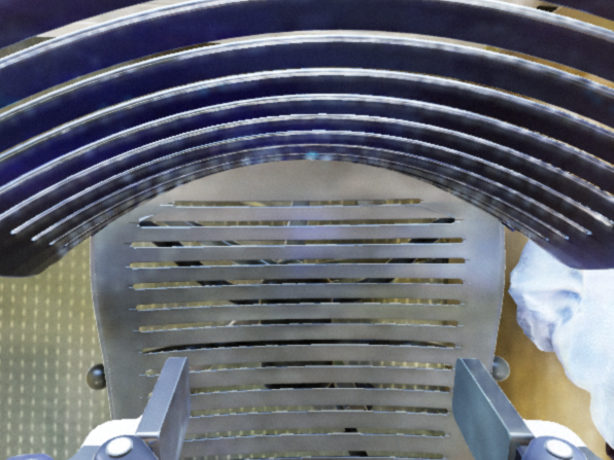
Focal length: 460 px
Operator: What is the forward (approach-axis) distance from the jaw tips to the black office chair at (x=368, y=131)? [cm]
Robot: 15.1
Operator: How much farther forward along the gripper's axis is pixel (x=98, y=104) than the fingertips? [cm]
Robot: 7.1
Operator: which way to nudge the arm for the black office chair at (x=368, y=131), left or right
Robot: right
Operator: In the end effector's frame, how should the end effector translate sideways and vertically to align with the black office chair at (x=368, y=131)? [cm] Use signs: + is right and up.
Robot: [4.1, 7.2]
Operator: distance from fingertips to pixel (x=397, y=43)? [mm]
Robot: 139
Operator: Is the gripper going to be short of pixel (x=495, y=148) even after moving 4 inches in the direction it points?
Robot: Yes.
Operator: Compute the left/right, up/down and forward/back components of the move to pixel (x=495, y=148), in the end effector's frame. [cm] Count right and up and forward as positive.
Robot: [11.6, 6.3, 13.4]
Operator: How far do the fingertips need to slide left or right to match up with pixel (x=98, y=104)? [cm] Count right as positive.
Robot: -9.8
